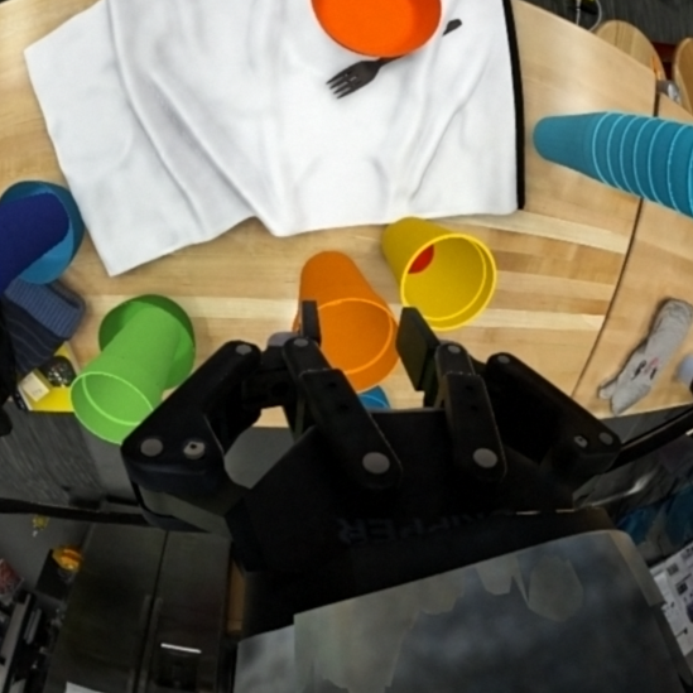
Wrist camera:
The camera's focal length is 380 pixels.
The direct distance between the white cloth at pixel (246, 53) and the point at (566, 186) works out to 0.40 metres.
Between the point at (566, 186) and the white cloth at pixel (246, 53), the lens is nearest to the white cloth at pixel (246, 53).
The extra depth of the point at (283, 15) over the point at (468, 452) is 0.17 metres.
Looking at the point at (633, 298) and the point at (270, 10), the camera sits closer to the point at (270, 10).
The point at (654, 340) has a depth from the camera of 0.55 metres.
